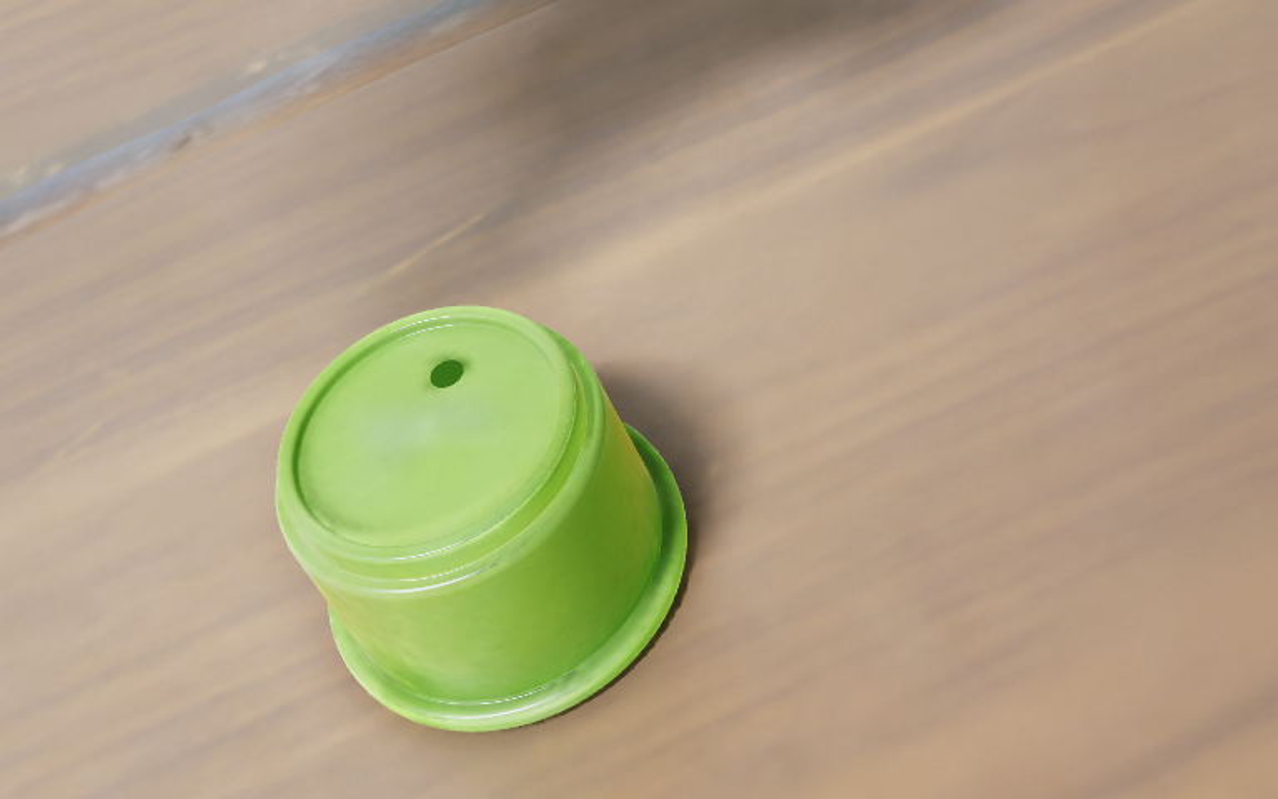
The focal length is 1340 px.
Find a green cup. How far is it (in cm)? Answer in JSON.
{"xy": [431, 510], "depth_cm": 15.1}
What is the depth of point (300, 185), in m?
0.24
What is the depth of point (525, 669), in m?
0.16
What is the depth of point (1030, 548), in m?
0.16
